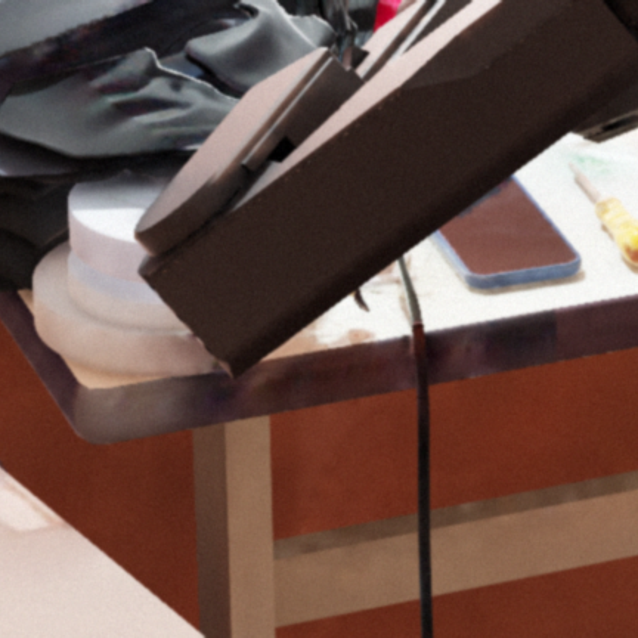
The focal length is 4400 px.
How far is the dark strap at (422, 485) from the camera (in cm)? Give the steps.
True span ≈ 24.0 cm
Endpoints: (408, 272), (432, 624)
Span in the image = √((432 - 408)² + (624 - 272)²) = 353 px
Depth = focal length × true span / span in the image = 4400 × 24.0 / 353 = 299.2 cm
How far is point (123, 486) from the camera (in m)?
3.476
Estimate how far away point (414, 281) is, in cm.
291.7
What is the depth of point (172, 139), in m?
2.828
